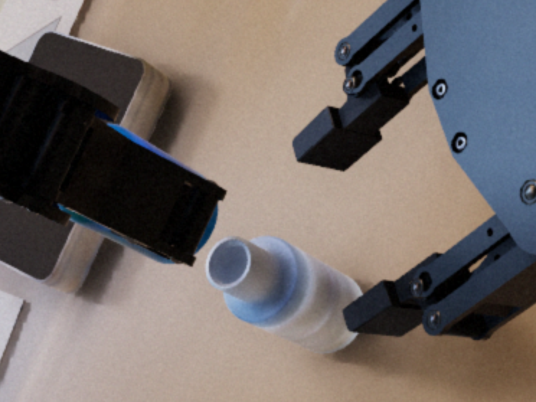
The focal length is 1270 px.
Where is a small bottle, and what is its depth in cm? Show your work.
Position in the image: (258, 288)
Edge pixels: (266, 331), (302, 250)
Size in the image = √((302 - 266)² + (331 - 250)²) = 89 px
Actual size ≈ 2.6 cm
Depth = focal length × actual size / size in the image = 1270 × 2.6 / 89 = 37.1 cm
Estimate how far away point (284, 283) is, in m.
0.362
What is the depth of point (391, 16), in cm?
33.0
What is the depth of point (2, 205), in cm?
47.2
